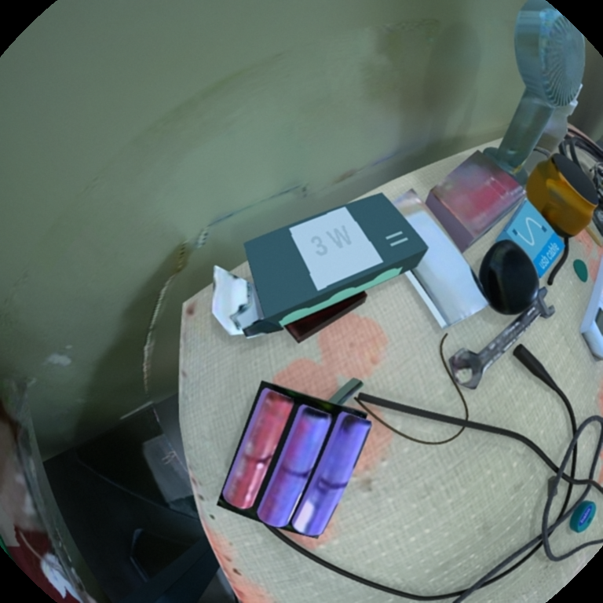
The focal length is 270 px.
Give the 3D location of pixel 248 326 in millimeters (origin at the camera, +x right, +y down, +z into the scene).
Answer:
(-29, 14, 146)

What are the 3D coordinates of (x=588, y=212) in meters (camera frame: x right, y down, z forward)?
(0.277, -0.086, 0.139)

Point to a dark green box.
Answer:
[306,275]

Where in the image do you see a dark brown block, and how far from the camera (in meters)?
(333, 311), 0.168 meters

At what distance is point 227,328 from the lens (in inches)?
6.50

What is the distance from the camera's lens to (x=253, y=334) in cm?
15.7

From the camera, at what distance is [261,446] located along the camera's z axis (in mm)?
114

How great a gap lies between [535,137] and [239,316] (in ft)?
1.01

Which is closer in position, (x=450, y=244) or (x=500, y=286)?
(x=500, y=286)

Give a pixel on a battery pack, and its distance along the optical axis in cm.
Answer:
(264, 482), 11.3 cm

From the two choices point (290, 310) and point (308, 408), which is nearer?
point (308, 408)

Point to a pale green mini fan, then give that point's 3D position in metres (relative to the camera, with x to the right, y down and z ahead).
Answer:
[510, 159], at (0.215, -0.145, 0.187)

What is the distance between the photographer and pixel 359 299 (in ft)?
0.56

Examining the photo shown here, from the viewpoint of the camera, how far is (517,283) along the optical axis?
0.14 meters

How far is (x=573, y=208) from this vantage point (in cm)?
14.6

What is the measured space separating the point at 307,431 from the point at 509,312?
160 mm

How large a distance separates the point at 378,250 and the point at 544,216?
0.21 metres

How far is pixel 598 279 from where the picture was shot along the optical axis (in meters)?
0.16

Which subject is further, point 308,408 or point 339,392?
point 339,392

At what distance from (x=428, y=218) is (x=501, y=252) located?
0.06 metres

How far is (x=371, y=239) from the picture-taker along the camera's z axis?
0.15 m
